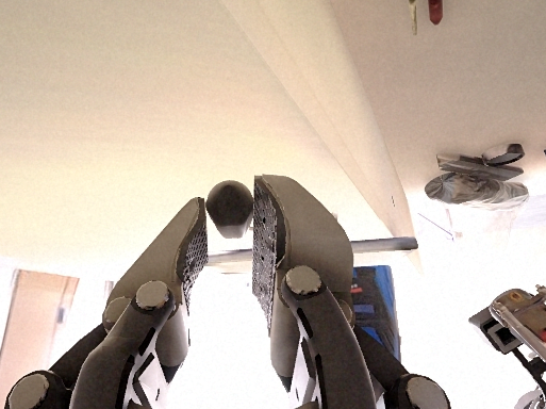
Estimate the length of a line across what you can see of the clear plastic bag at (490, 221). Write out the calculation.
Actual span ~ 11.5 cm
Endpoints: (453, 239), (526, 206)
Span in pixels = sqrt((526 - 453)**2 + (239 - 206)**2) = 80 px
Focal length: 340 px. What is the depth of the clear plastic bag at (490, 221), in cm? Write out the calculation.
Distance from the camera = focal length * actual span / span in pixels = 340 * 11.5 / 80 = 48.9 cm
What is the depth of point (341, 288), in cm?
9.2
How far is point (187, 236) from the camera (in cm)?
10.8
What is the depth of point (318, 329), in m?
0.070
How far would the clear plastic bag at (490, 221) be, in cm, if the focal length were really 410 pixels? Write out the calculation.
Distance from the camera = focal length * actual span / span in pixels = 410 * 11.5 / 80 = 58.9 cm
